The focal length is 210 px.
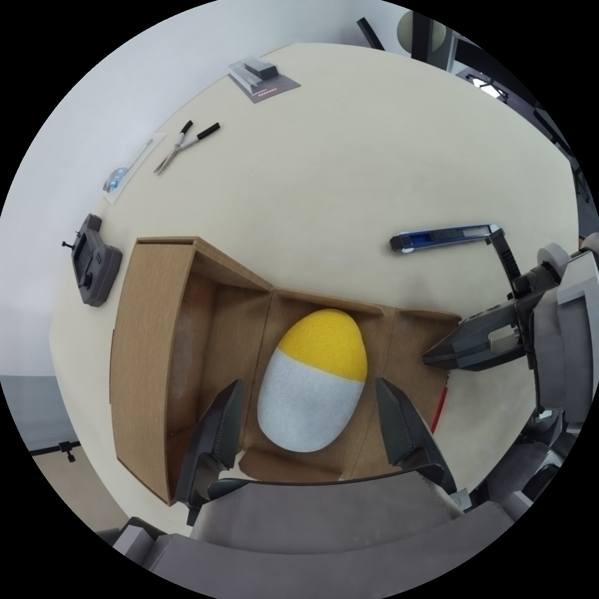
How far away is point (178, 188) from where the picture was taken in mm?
228

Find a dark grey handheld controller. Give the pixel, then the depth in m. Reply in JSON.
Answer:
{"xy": [96, 266], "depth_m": 0.203}

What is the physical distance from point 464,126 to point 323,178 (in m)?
0.239

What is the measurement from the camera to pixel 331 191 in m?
0.178

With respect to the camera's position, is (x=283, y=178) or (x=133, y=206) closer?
(x=283, y=178)

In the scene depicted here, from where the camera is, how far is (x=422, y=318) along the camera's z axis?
0.142 meters

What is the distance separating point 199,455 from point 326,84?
443mm

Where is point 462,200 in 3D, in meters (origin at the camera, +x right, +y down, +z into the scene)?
(0.159, -0.096, 0.150)

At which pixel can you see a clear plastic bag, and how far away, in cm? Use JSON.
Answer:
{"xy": [121, 173], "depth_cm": 26.6}

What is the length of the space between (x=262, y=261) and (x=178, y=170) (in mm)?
221

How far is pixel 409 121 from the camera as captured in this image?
0.576 ft

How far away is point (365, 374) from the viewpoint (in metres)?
0.122

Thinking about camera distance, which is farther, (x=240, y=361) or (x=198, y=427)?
(x=240, y=361)

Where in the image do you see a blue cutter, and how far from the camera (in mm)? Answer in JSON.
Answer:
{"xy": [412, 238], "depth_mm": 151}

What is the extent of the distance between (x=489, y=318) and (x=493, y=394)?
0.317 ft

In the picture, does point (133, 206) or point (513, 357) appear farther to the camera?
point (133, 206)

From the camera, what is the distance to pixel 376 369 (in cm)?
14.5

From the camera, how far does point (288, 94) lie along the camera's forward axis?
225 millimetres

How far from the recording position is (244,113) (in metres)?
0.234

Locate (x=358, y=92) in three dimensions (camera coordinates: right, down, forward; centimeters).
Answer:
(8.6, -30.4, 20.0)

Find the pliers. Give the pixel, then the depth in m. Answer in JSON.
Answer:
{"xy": [175, 152], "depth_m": 0.244}
